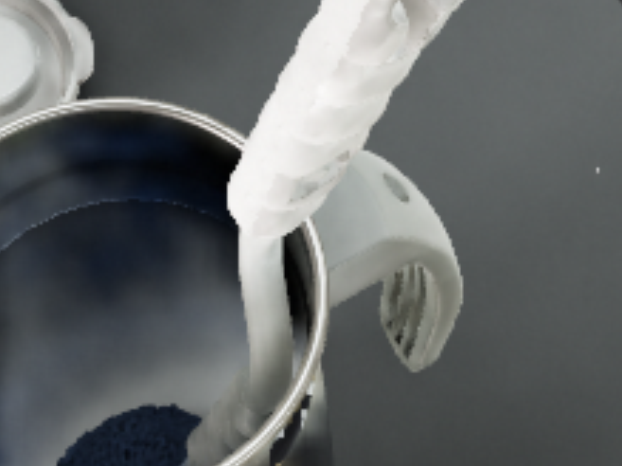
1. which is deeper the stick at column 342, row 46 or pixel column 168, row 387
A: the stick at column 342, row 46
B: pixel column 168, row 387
B
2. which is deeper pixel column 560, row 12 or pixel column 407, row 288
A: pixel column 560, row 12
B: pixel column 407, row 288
A
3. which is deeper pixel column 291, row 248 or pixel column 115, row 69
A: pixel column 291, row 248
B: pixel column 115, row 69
B
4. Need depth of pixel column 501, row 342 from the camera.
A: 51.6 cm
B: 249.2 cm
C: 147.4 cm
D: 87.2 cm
A
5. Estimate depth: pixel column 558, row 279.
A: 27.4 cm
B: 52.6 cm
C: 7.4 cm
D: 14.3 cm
B
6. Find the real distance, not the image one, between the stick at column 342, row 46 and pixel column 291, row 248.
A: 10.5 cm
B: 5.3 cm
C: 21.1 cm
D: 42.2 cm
A
